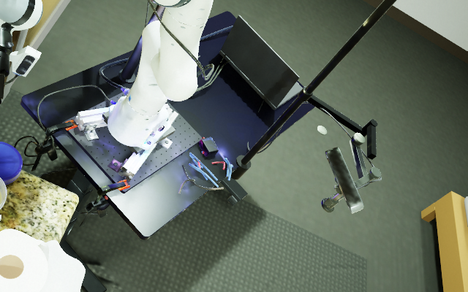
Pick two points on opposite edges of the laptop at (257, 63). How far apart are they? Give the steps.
Actual size ≈ 39.0 cm
Endpoints: (228, 33), (291, 98)
Apparent size = √((291 - 228)² + (98 - 33)²) = 91 px
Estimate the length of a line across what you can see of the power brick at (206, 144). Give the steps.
Actual size ≈ 6.6 cm
Endpoints: (204, 138), (212, 155)
Apparent size = √((212 - 204)² + (155 - 138)²) = 19 px
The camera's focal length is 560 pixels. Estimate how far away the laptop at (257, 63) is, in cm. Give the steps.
Distance = focal length · actual size / apparent size = 560 · 39.0 / 91 = 240.0 cm
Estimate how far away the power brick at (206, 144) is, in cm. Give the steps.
Distance = focal length · actual size / apparent size = 560 · 6.6 / 19 = 194.5 cm
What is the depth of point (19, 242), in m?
0.96
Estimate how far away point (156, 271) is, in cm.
247.7
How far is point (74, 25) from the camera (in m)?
3.10
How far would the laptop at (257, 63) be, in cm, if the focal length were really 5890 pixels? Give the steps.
Distance = focal length · actual size / apparent size = 5890 · 39.0 / 91 = 2524.3 cm
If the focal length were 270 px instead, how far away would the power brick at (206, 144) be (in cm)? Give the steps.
Distance = focal length · actual size / apparent size = 270 · 6.6 / 19 = 93.8 cm
